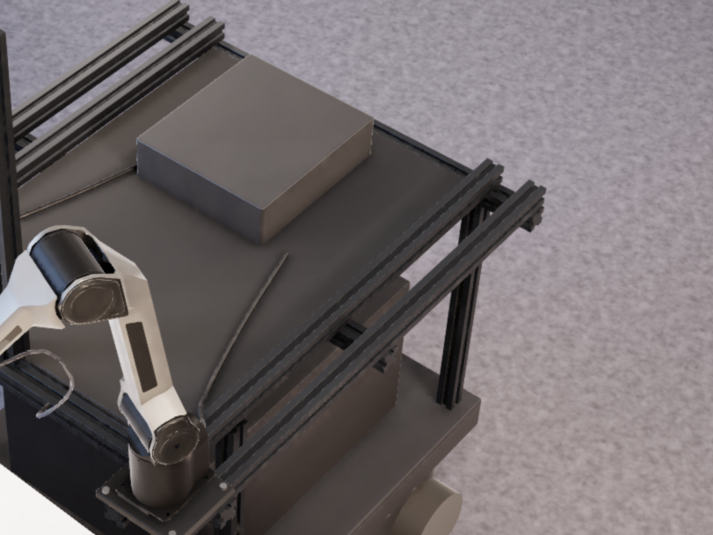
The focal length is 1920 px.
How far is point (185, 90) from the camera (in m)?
2.897
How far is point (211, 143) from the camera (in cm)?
270.3
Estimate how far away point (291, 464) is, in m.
2.862
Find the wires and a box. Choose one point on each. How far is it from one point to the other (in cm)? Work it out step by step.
Wires: at (109, 179), depth ≈ 273.8 cm
Box: at (288, 147), depth ≈ 270.4 cm
Difference across the image ≈ 25.9 cm
Depth difference = 273.8 − 270.4 = 3.4 cm
Straight-line distance = √(difference across the image² + depth difference²) = √(25.9² + 3.4²) = 26.1 cm
